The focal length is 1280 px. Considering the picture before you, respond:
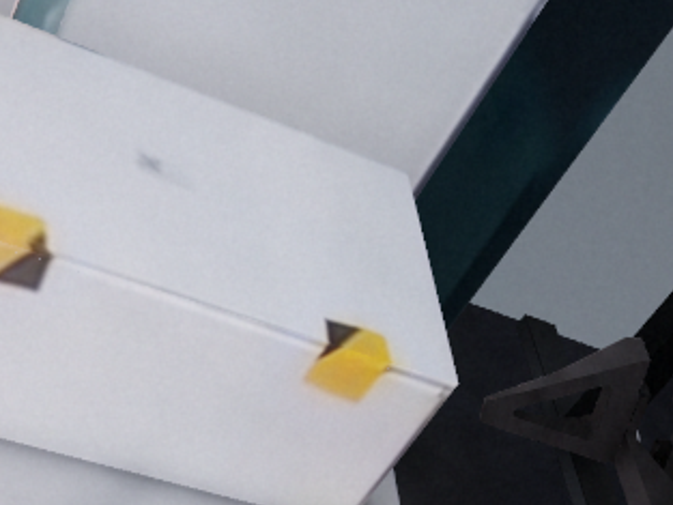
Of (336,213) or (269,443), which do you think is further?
(336,213)

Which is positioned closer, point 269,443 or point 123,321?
point 123,321

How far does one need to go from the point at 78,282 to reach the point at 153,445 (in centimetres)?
13.0

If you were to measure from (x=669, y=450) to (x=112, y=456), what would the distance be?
1.016ft

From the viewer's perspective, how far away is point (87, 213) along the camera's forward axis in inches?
27.08

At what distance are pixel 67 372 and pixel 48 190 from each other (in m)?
0.101

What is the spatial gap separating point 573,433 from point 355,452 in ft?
0.540

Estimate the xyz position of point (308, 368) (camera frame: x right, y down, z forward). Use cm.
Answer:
(-1.6, 6.5, 71.5)

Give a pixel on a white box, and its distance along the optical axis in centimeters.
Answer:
[44, 246], 64.8 centimeters

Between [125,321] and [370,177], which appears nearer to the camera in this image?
[125,321]

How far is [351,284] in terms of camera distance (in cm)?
76.2

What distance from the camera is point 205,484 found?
2.509 ft

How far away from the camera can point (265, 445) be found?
75.0 centimetres

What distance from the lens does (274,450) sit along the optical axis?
2.471ft

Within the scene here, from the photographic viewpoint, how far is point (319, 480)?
77.5cm

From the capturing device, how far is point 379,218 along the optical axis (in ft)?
2.758

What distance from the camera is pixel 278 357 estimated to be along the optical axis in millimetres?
707

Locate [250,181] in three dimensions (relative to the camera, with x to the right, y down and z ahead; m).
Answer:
(-0.054, -0.044, 0.798)
